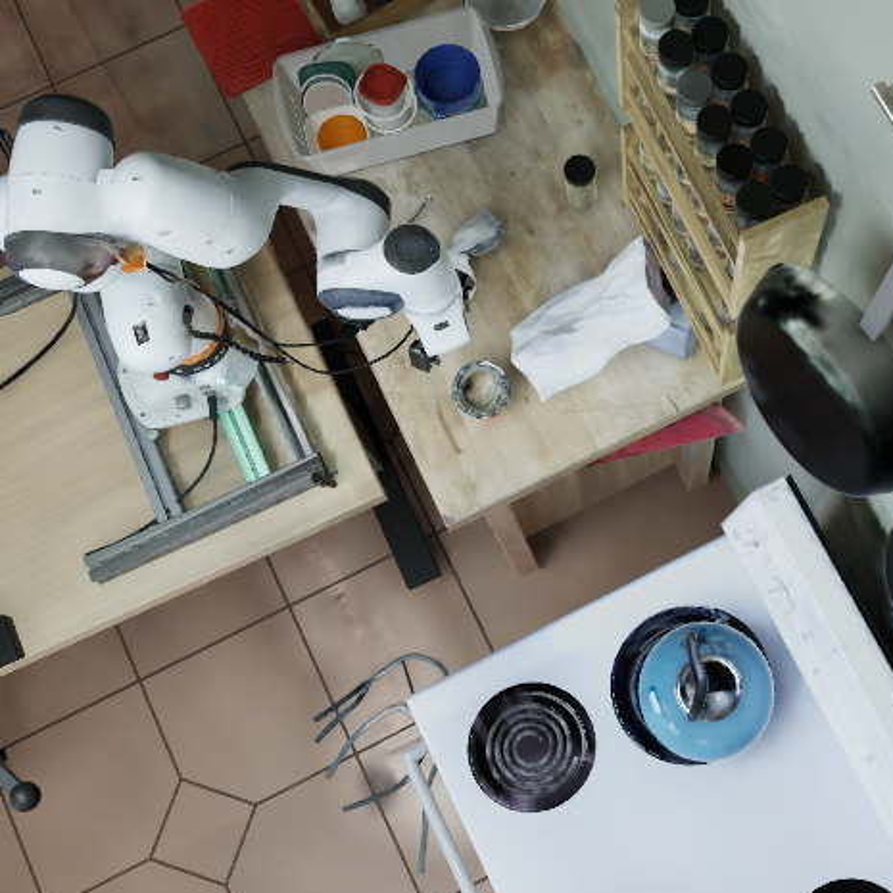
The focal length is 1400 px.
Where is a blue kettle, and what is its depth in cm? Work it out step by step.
Location: (676, 724)
Edges: (706, 622), (706, 762)
Apparent size = 762 - 622 = 140 px
Real size ≈ 19.6 cm
Distance from the camera = focal length · real size / apparent size = 1400 · 19.6 / 140 = 196.0 cm
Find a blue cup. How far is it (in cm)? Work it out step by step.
Location: (458, 77)
Edges: (419, 93), (479, 64)
Apparent size = √((479 - 419)² + (93 - 64)²) = 67 px
Real size ≈ 10.9 cm
Distance from the camera = focal length · real size / apparent size = 1400 · 10.9 / 67 = 227.8 cm
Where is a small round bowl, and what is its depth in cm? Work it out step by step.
Location: (484, 398)
Edges: (451, 389), (510, 389)
Apparent size = 510 - 451 = 59 px
Real size ≈ 8.9 cm
Distance from the camera = focal length · real size / apparent size = 1400 · 8.9 / 59 = 211.2 cm
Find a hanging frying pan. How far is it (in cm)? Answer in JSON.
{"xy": [797, 358], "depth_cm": 132.6}
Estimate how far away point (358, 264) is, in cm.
178.5
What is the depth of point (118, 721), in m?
2.97
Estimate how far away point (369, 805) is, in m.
2.92
